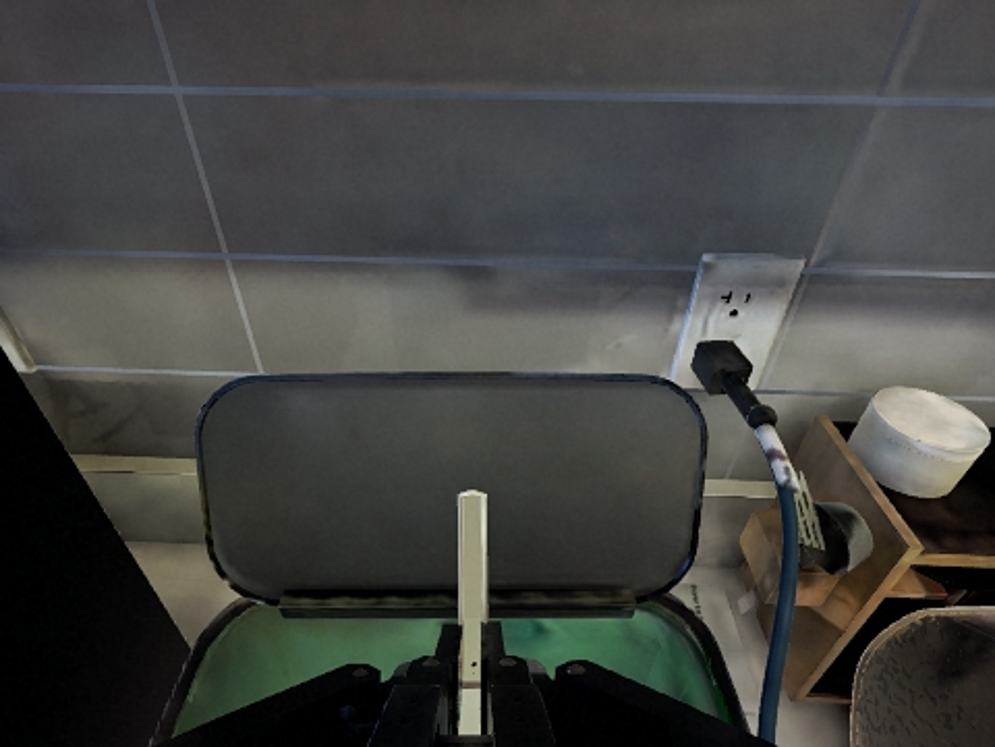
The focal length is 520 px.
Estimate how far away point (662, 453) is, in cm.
24.7
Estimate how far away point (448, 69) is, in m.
0.30
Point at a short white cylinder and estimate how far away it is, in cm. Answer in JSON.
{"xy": [946, 440], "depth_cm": 32.2}
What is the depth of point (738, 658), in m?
0.45
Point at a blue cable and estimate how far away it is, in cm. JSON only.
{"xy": [794, 532], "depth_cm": 27.8}
